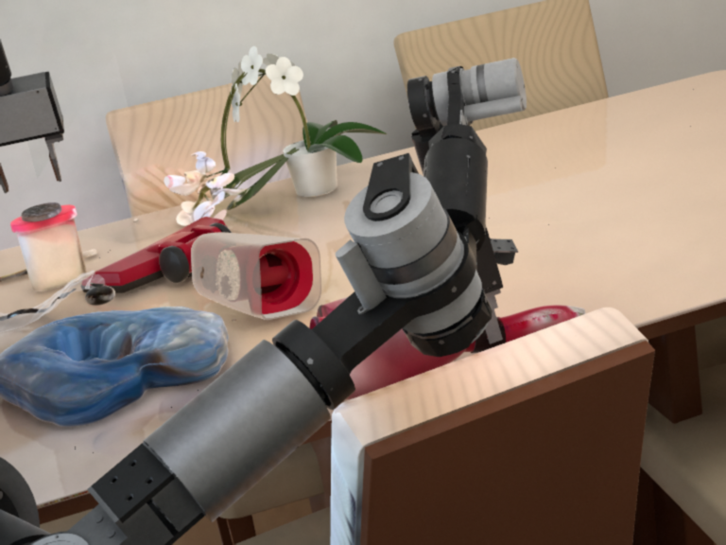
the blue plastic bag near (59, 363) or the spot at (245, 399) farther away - the blue plastic bag near (59, 363)
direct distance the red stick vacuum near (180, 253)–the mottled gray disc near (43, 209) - 0.25 metres
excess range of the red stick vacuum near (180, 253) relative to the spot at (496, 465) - 0.67 metres
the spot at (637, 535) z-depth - 2.24 metres
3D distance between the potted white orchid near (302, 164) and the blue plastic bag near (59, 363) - 0.71 metres
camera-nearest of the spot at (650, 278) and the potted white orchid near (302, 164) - the spot at (650, 278)
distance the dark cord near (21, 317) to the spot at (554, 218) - 0.81 metres
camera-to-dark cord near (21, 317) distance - 2.02 metres
